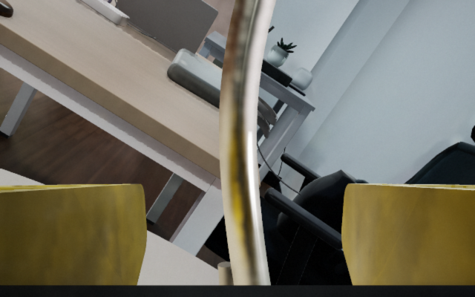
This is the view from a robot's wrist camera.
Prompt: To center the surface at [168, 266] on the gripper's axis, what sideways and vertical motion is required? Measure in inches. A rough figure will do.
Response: 3 inches to the left, then 8 inches down

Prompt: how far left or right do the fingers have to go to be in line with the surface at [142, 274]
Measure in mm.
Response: 85 millimeters to the left

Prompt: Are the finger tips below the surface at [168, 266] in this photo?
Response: no

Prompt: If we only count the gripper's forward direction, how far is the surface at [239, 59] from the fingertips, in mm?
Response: ~9 millimeters

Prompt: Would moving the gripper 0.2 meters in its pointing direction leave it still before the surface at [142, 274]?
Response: yes

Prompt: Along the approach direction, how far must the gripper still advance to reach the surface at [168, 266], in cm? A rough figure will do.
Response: ~30 centimeters

